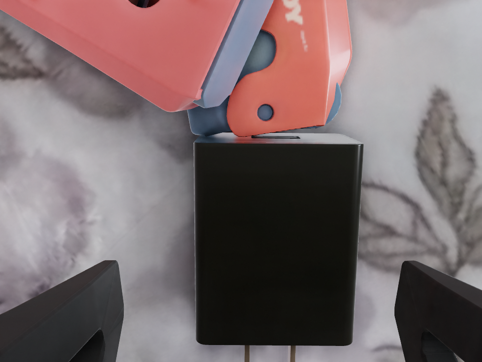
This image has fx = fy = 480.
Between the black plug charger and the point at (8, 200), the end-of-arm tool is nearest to the black plug charger.
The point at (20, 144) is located 86 millimetres from the end effector's fingertips.
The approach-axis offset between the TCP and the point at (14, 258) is 41 millimetres.
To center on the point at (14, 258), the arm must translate left.
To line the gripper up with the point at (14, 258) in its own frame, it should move 74 millimetres left and 21 millimetres down.
